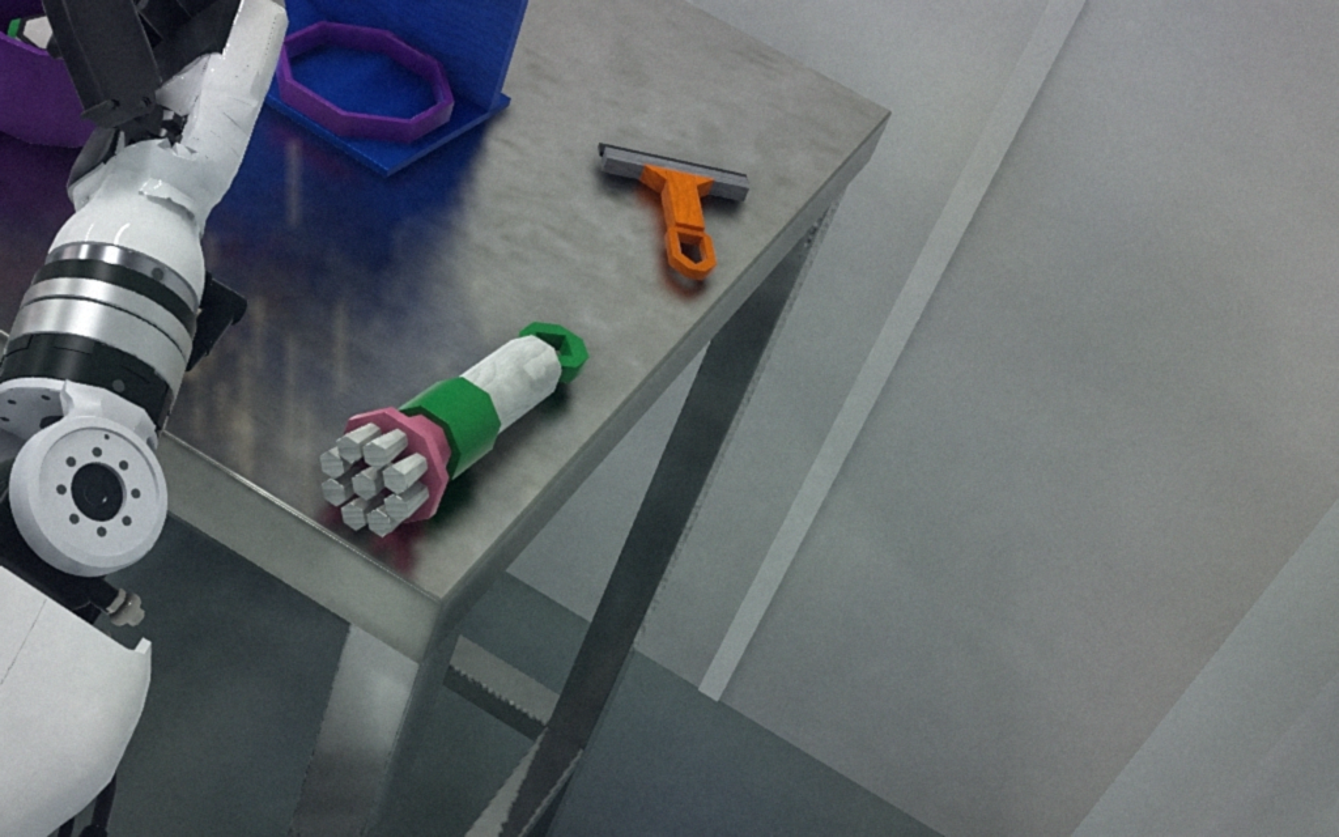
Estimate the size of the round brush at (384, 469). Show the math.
True size ≈ 5.0 cm
Edges: (323, 493), (448, 445)
Size in the image = sqrt((448 - 323)^2 + (493 - 445)^2) = 134 px
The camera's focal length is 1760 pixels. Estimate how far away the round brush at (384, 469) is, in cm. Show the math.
Depth = focal length * true size / size in the image = 1760 * 5.0 / 134 = 65.7 cm
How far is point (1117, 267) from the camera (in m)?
1.300
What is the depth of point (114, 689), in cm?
53.0
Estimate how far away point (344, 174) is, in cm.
82.9
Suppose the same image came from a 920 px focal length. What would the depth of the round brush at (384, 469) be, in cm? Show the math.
Depth = focal length * true size / size in the image = 920 * 5.0 / 134 = 34.3 cm
